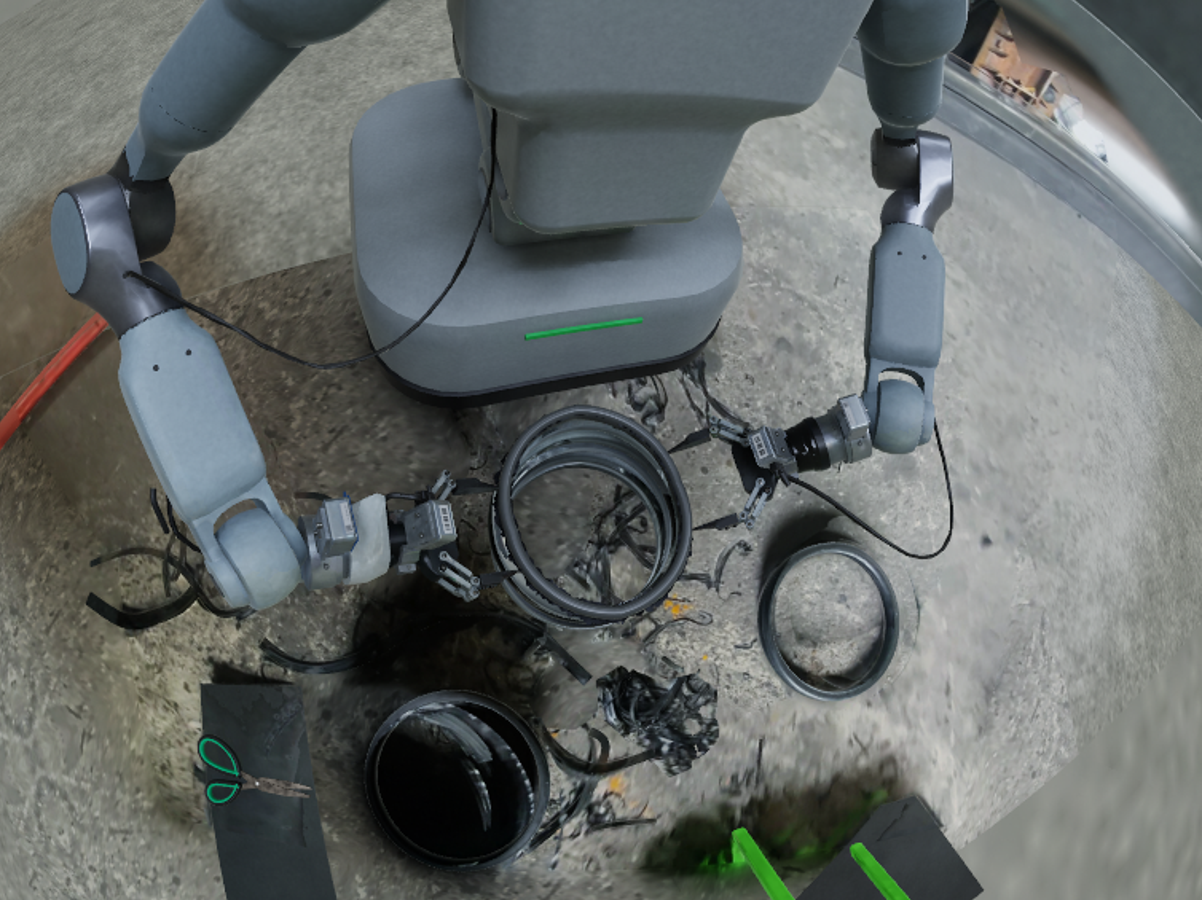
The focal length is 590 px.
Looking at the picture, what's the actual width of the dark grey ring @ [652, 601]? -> Roughly 231mm
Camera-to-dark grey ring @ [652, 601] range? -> Roughly 678mm
